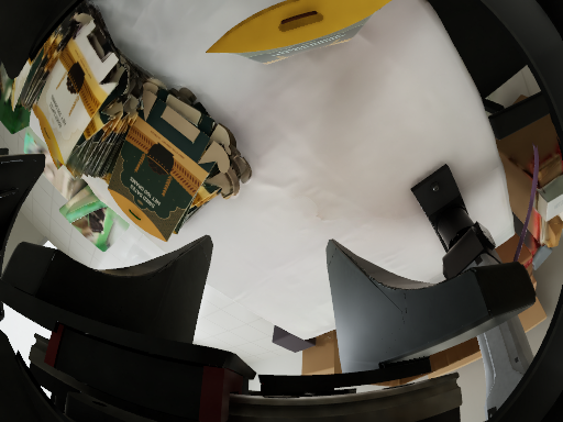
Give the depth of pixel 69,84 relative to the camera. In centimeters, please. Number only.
22.6
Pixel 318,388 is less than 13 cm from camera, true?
yes
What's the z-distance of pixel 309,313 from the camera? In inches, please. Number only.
22.9
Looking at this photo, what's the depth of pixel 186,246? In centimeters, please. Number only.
11.5
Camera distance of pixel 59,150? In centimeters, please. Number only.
26.6
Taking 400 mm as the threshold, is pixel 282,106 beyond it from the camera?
no
